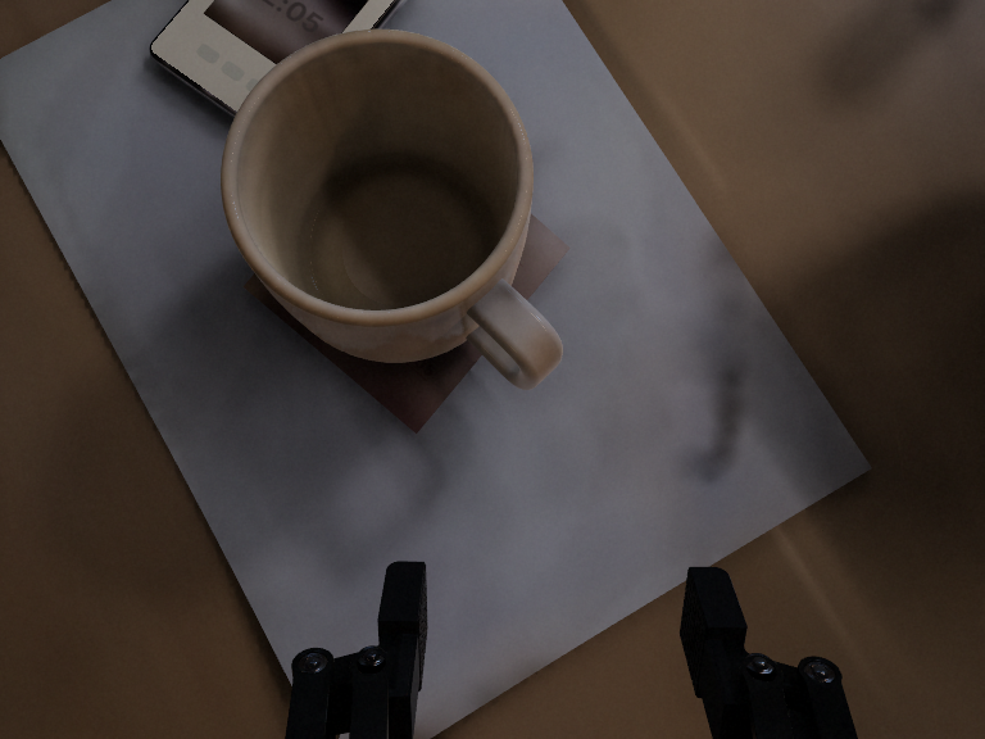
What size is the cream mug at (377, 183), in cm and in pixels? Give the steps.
Actual span ~ 9.7 cm
Edges: (353, 31), (406, 361)
Apparent span = sqrt((406 - 353)**2 + (361 - 31)**2) = 334 px
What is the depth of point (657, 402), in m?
0.316
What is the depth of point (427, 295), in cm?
31.3
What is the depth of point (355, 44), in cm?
25.0
